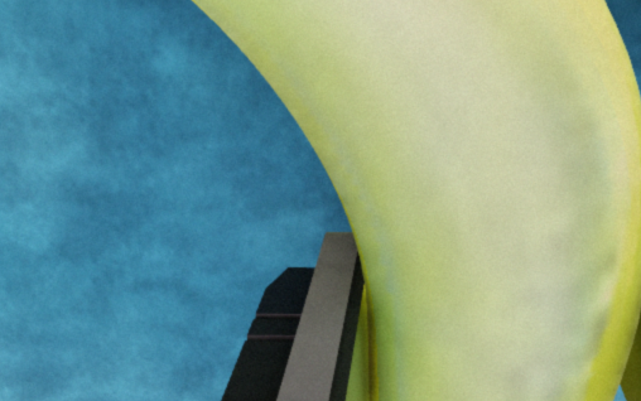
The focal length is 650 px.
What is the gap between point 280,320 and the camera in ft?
0.272

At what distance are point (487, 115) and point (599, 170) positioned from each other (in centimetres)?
1.4

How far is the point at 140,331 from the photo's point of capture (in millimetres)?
224

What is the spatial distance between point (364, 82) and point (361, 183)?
12 mm

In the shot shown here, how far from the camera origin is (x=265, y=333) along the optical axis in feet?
0.266

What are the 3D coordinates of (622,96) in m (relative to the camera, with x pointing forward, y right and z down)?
(0.066, 0.033, -0.011)

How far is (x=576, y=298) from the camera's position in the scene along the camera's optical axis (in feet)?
0.224

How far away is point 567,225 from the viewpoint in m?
0.065

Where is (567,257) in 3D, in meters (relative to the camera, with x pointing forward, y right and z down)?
(0.067, 0.026, 0.006)

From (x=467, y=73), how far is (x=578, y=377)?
0.123 feet

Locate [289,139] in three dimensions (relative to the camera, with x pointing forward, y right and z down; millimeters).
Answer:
(185, -8, -17)

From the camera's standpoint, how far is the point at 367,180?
6.9 cm

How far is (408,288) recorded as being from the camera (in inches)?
2.91

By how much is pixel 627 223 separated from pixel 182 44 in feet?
0.448

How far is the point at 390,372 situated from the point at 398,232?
0.020 meters

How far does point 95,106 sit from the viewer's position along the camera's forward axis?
189 mm

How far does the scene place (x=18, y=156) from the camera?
7.87 inches
